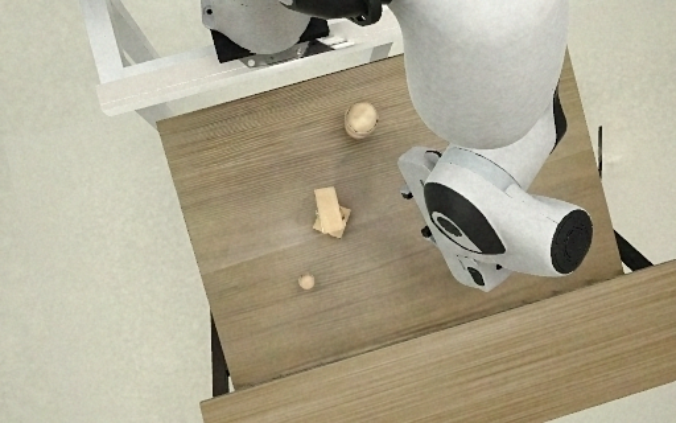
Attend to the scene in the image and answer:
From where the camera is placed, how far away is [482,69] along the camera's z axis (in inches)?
15.81

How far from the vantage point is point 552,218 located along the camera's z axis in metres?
0.673

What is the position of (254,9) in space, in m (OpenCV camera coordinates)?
(-0.108, -0.259, 0.865)

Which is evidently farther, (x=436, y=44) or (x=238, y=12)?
(x=238, y=12)

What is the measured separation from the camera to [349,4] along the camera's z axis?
37.9 cm

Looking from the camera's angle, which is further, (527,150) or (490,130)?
(527,150)

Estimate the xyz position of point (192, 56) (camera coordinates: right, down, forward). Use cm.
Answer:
(-23.0, -24.4, 105.7)

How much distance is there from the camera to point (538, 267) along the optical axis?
696mm

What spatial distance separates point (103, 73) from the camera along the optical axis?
1048mm

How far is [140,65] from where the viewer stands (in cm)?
105.2

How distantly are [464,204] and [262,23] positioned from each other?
41.2 cm

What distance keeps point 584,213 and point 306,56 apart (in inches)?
20.03

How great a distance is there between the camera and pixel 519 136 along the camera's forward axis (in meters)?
0.496

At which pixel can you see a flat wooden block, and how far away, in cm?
(329, 201), 92.6 cm

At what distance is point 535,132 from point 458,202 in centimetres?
10.8

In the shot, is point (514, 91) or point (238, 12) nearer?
point (514, 91)

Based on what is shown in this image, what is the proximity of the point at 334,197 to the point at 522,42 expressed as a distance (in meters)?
0.557

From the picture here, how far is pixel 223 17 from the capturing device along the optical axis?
0.932 m
